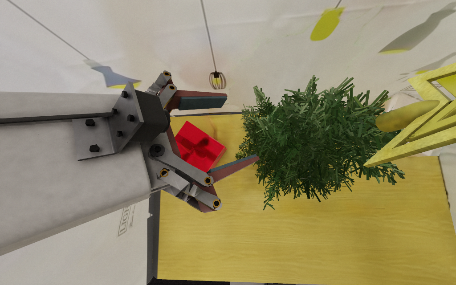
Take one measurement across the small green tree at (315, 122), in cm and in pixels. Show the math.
Physical size ~ 19.1 cm
Edge pixels: (308, 83), (329, 194)
Size in pixels = sqrt((329 - 308)**2 + (194 - 83)**2) = 113 px
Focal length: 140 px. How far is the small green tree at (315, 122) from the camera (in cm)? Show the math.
Depth = focal length * physical size / size in pixels = 140 * 19.1 / 113 = 23.7 cm
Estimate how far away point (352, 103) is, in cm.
18.1
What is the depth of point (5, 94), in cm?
8.0
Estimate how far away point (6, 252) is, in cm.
7.3
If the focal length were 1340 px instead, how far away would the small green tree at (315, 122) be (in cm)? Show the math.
Depth = focal length * physical size / size in pixels = 1340 * 19.1 / 113 = 226.5 cm
